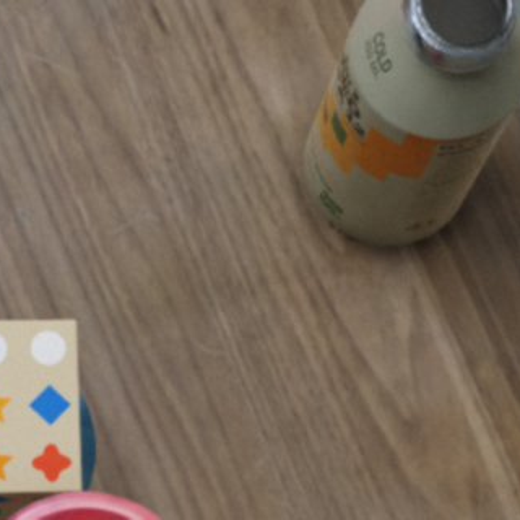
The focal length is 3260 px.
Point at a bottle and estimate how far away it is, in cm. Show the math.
Location: (372, 169)
Opposite edges: (331, 78), (495, 143)
Apparent size = √((495 − 331)² + (143 − 78)²) = 176 px
Physical size ≈ 6.4 cm
Depth = focal length × physical size / apparent size = 3260 × 6.4 / 176 = 118.5 cm
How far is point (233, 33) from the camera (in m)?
1.301
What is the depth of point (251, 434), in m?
1.255
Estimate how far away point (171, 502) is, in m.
1.245
